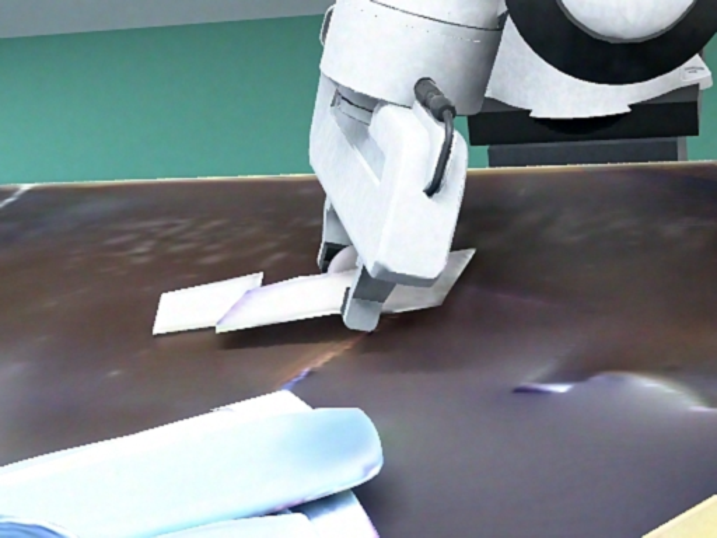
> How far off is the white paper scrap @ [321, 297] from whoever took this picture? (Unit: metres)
0.761 m
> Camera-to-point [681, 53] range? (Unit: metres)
0.595 m
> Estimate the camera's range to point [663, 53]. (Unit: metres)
0.592 m
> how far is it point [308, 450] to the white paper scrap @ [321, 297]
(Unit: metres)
0.200 m
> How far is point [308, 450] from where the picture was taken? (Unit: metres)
0.569 m
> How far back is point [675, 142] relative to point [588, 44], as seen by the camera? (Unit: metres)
0.416 m
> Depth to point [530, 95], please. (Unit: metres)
1.032 m
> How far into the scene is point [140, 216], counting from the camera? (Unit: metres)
0.997 m
